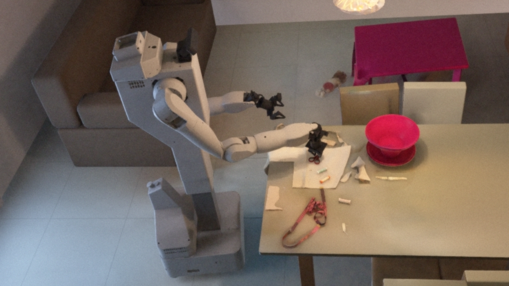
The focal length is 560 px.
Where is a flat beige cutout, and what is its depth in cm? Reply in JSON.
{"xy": [270, 201], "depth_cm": 289.1}
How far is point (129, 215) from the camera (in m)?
4.01
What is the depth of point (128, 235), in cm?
387.7
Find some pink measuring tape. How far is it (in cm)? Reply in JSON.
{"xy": [311, 209], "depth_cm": 278.7}
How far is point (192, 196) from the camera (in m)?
3.28
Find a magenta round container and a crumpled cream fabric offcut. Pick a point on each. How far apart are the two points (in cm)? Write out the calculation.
Magenta round container: pixel (391, 130), depth ≈ 303.6 cm
Crumpled cream fabric offcut: pixel (364, 176), depth ≈ 290.0 cm
Gap across the image ≈ 29.4 cm
Depth gap = 303.6 - 290.0 = 13.6 cm
Straight-line distance = sqrt(gap across the image^2 + depth gap^2) = sqrt(29.4^2 + 13.6^2) = 32.4 cm
